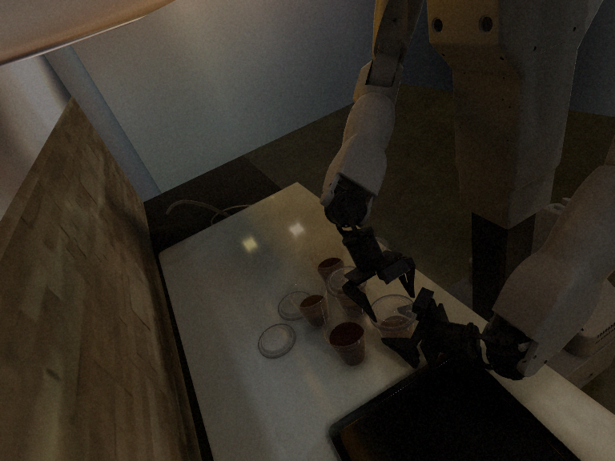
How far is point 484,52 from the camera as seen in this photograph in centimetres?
67.4

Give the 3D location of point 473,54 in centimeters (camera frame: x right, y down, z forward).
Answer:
(32.8, -34.9, 70.3)

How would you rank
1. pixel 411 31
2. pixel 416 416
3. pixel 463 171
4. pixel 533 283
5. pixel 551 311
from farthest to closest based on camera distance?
pixel 463 171
pixel 411 31
pixel 416 416
pixel 533 283
pixel 551 311

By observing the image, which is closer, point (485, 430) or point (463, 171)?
point (485, 430)

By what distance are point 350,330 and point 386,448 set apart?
0.217m

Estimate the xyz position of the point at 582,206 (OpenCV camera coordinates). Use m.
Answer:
(0.405, -0.035, 0.524)

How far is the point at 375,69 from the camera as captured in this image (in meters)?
0.855

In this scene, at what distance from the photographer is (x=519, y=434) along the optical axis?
0.569m

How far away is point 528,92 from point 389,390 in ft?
2.114

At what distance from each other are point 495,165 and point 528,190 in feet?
0.374

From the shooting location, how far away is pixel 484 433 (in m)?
0.583

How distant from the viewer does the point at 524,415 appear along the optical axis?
586 millimetres

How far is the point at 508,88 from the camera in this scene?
2.355 feet

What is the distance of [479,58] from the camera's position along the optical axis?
0.705 metres

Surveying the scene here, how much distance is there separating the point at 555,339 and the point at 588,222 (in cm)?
18.0

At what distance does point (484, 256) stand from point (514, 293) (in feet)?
1.795

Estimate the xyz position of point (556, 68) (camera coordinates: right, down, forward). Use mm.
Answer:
(496, -323, 710)

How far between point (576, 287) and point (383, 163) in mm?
371

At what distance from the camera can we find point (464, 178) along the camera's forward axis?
0.965 meters

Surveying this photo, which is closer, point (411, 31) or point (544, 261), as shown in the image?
point (544, 261)

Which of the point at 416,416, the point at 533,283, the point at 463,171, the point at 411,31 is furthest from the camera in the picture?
the point at 463,171

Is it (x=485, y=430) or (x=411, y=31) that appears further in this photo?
(x=411, y=31)

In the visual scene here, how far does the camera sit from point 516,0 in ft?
1.958
